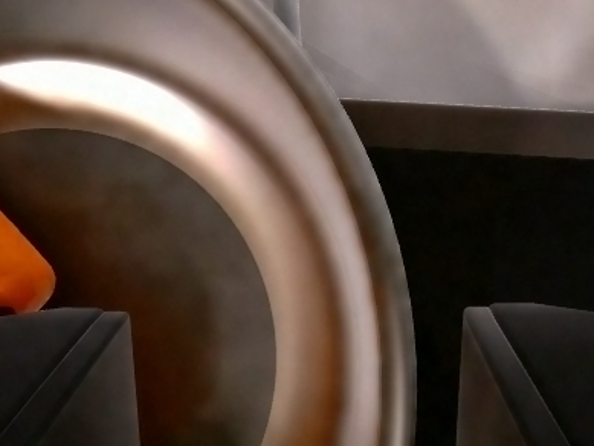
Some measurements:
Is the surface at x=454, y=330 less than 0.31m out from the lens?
yes
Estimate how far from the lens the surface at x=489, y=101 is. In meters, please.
0.139m
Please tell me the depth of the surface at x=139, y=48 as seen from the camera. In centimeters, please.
12.8cm
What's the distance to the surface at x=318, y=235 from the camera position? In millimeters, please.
127mm
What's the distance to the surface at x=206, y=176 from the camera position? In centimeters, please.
13.5cm
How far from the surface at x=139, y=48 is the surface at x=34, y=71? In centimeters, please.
2.2cm
